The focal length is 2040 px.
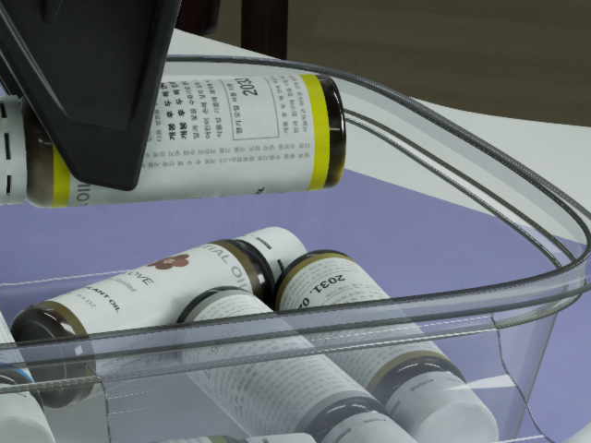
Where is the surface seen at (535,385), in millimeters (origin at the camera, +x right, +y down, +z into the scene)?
(56, 39, 481)

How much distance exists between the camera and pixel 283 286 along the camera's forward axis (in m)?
0.48

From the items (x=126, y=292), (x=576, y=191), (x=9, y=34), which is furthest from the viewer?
(x=576, y=191)

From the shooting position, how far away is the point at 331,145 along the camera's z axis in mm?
408

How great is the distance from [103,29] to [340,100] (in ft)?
0.17

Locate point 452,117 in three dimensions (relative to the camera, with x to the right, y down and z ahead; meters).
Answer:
(0.050, -0.033, 0.653)

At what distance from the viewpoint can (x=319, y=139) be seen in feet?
1.33

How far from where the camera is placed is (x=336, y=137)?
0.41 meters

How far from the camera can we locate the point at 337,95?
41.0 cm

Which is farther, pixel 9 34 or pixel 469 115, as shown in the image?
pixel 469 115

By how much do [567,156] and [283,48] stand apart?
13.88 inches

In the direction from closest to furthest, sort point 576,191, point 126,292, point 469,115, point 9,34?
point 9,34 → point 126,292 → point 576,191 → point 469,115

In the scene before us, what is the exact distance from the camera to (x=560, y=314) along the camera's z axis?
0.52 metres

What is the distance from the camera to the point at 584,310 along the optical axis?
52.1 centimetres

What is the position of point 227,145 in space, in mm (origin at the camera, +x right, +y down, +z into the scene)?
(-13, -15, 403)

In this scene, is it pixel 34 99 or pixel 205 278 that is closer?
pixel 34 99

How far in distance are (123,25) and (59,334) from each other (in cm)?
8.3

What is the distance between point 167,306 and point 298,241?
0.05 metres

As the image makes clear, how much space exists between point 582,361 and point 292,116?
0.12 m

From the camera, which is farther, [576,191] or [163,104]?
[576,191]

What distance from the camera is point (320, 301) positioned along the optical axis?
0.47m

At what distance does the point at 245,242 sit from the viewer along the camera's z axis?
0.49 meters
